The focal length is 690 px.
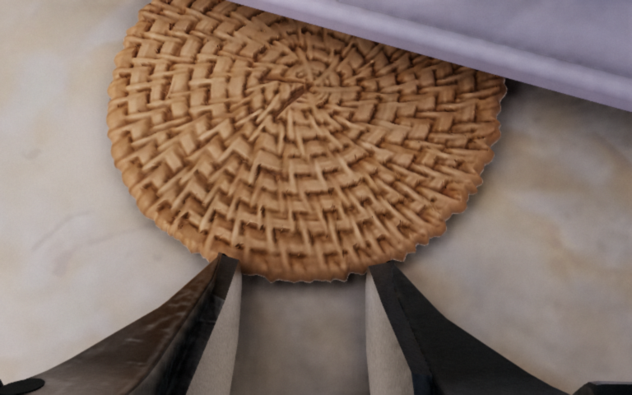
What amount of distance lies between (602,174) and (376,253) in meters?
0.061

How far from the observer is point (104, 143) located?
0.562 ft

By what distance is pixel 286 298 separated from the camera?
0.158 meters

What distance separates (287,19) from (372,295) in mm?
79

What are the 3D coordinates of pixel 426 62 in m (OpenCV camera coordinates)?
(0.028, -0.034, 0.172)

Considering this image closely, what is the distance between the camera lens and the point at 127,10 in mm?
185

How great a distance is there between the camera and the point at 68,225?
0.164 meters

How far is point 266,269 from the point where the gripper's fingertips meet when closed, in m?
0.011

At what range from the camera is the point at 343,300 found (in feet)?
0.516

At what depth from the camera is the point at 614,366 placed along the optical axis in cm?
15.2

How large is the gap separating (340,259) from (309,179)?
21 millimetres

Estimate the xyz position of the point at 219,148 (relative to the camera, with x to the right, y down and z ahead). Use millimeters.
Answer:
(-23, -12, 163)

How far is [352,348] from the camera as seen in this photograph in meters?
0.154

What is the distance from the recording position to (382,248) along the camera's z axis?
0.155 metres

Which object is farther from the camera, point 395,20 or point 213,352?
point 395,20

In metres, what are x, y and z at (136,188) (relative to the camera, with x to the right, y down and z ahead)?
(-0.042, -0.002, 0.160)

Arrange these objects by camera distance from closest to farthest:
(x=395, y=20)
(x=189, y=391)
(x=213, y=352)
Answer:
(x=189, y=391)
(x=213, y=352)
(x=395, y=20)

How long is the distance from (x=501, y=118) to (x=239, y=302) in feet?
0.263

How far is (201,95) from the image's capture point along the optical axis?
16.8 cm

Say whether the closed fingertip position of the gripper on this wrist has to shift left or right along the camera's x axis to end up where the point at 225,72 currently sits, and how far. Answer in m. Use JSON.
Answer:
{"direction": "left", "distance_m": 0.019}

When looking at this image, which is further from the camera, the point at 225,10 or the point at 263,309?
the point at 225,10

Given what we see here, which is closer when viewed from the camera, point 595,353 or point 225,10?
point 595,353

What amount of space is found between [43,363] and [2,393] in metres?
0.084

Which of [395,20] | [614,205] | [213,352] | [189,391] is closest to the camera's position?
[189,391]

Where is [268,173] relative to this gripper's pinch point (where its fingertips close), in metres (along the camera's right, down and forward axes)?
(-0.007, -0.017, 0.016)

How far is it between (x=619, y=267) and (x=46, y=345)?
0.132m

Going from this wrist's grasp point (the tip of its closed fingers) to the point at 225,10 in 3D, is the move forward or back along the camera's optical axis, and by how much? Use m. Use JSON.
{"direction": "forward", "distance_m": 0.031}
